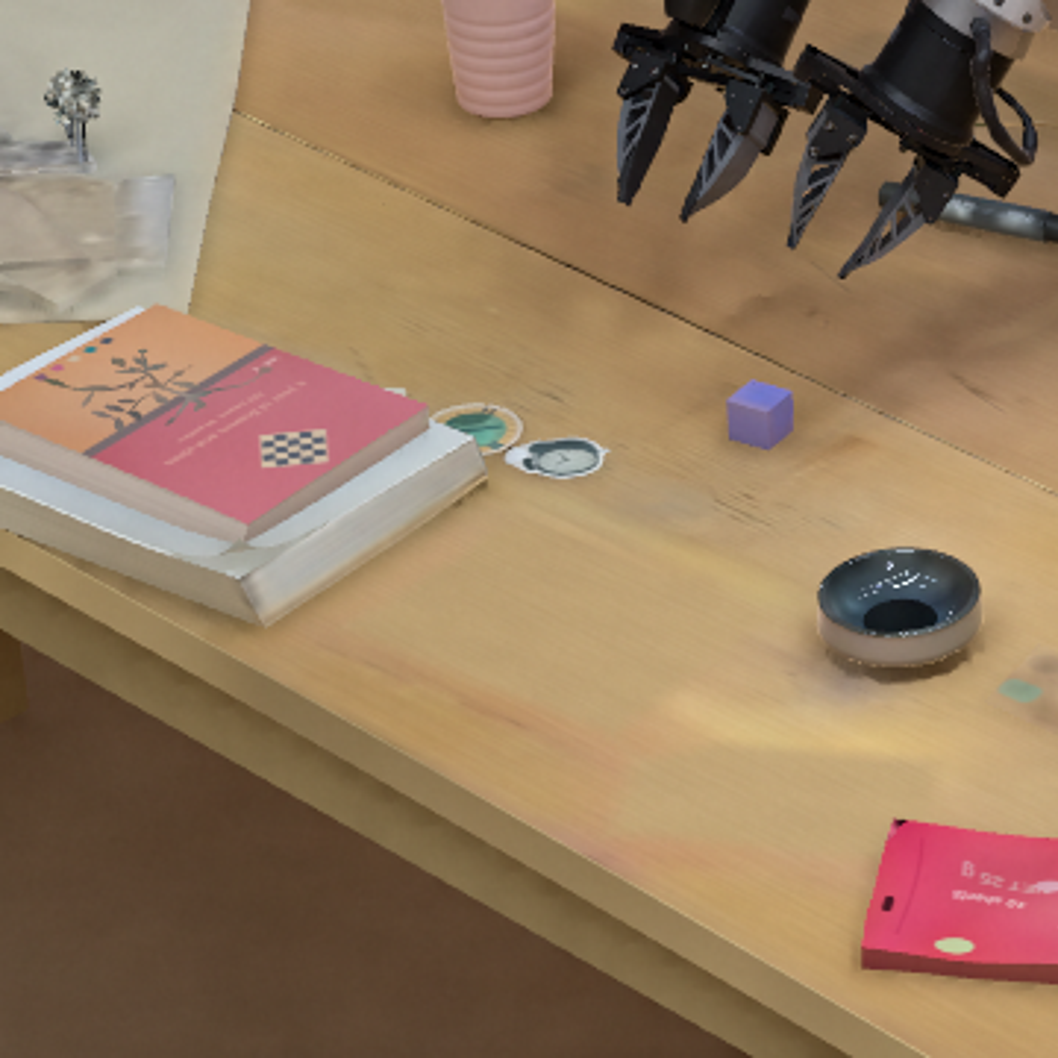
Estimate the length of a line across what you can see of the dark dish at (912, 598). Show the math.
Real size ≈ 9.3 cm
Edge pixels: (817, 606), (980, 606)
Size in pixels = 980 − 817 = 163 px
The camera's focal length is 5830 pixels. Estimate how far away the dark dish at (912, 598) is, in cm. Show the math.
Distance from the camera = focal length × real size ÷ size in pixels = 5830 × 9.3 ÷ 163 = 332.6 cm
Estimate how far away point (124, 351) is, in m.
3.56
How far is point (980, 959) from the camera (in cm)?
306.1
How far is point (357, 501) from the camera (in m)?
3.43
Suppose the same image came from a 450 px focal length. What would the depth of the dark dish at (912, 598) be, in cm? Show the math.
Distance from the camera = focal length × real size ÷ size in pixels = 450 × 9.3 ÷ 163 = 25.7 cm
